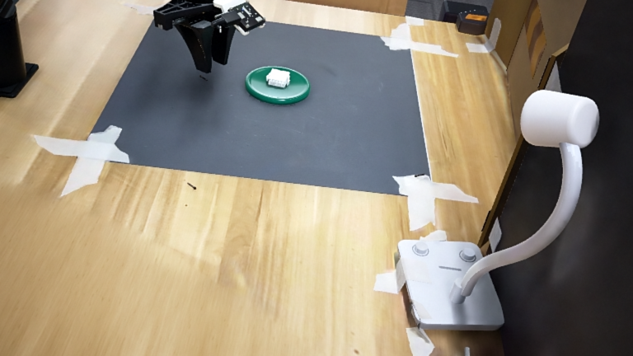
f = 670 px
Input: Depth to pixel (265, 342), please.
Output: 22.7 inches
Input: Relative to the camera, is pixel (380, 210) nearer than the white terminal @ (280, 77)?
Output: Yes
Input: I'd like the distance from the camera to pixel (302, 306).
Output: 24.1 inches
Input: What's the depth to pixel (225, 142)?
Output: 31.3 inches
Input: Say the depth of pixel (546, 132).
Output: 17.8 inches
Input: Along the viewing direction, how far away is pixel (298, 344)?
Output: 22.8 inches
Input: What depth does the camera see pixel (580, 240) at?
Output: 18.6 inches
